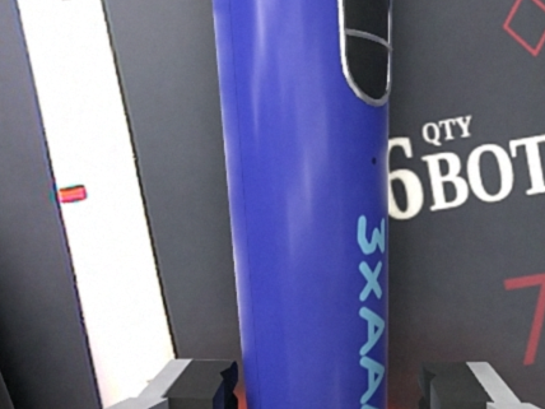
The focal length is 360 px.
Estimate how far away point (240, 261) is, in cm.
7.4
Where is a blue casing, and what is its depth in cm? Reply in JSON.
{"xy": [311, 38], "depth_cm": 6.4}
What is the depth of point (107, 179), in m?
0.11
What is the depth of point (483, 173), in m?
0.10
